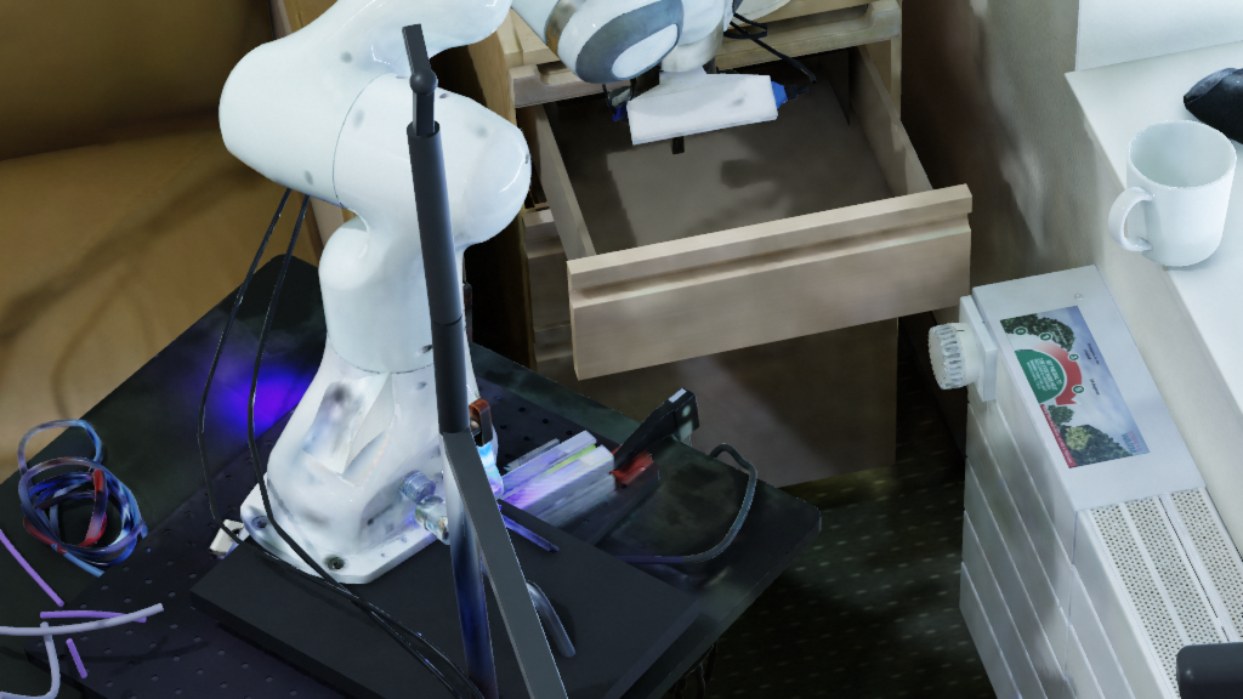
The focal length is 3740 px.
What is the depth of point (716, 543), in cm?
305.6
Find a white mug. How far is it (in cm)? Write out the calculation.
Location: (1182, 226)
Endpoints: (1156, 263), (1191, 121)
Size in pixels = √((1191 − 1156)² + (263 − 121)²) = 146 px
Actual size ≈ 12.6 cm
Depth = focal length × actual size / size in pixels = 3740 × 12.6 / 146 = 322.8 cm
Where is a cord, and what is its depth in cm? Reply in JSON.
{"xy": [734, 453], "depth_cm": 313.0}
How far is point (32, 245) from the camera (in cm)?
377.8
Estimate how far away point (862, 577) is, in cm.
401.6
